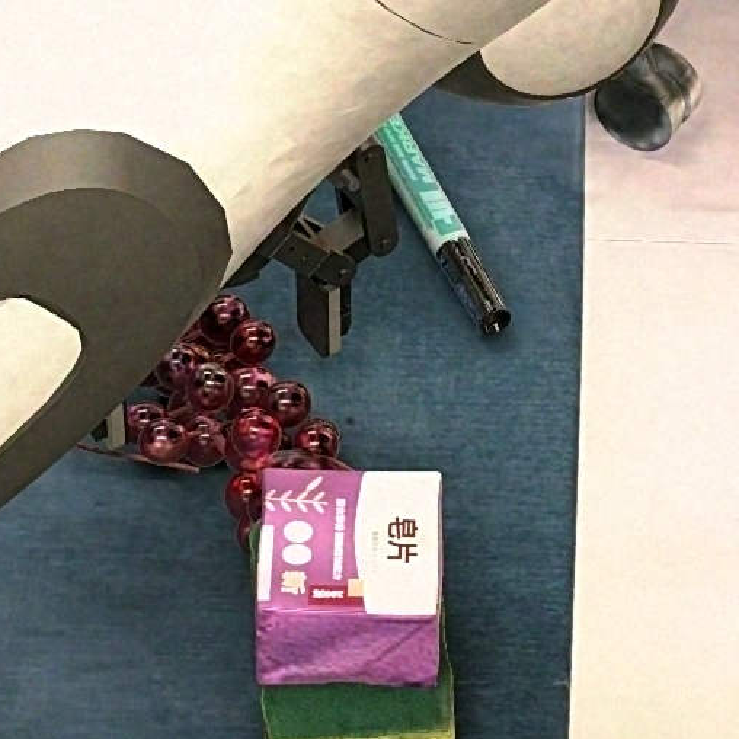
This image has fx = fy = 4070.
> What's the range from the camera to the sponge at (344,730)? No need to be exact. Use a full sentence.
From where the picture was taken, the sponge at (344,730) is about 143 centimeters away.
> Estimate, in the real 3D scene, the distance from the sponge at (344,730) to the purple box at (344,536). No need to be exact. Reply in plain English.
Straight-line distance, the sponge at (344,730) to the purple box at (344,536): 7 centimeters.
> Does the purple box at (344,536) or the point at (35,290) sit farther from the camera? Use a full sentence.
Looking at the purple box at (344,536) and the point at (35,290), the one further back is the purple box at (344,536).
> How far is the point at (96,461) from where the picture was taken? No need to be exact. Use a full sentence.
Looking through the camera, the point at (96,461) is about 156 centimeters away.
